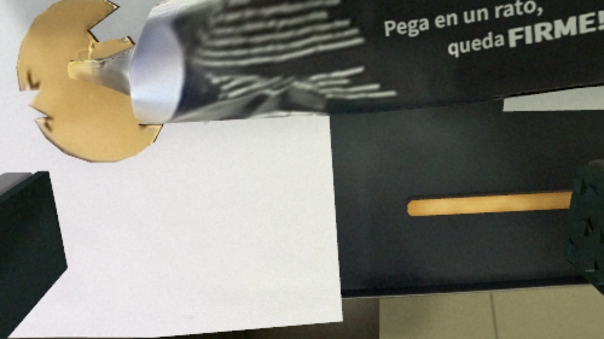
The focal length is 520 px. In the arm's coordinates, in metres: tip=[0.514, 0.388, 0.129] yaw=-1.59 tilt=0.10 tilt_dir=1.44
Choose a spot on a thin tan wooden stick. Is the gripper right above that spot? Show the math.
Thin tan wooden stick: at (430, 203)
Spot straight below the gripper: (328, 123)
Offset right in the image ~ 0.036 m
Offset up in the image ~ -0.028 m
Image right, in the arm's axes = (cos(yaw), sin(yaw)) = (cos(-1.59), sin(-1.59)) = (-0.019, -1.000)
Image up, in the arm's axes = (-sin(yaw), cos(yaw)) = (1.000, -0.019)
Move = offset right * image right + offset up * image up = 0.036 * (-0.019, -1.000) + (-0.028) * (1.000, -0.019) = (-0.029, -0.035) m
New position = tip + move = (0.514, 0.388) + (-0.029, -0.035) = (0.485, 0.353) m
Distance to move = sqrt((-0.029)**2 + (-0.035)**2) = 0.045 m
Lined up (within 0.02 m)? 0.045 >= 0.02, so no
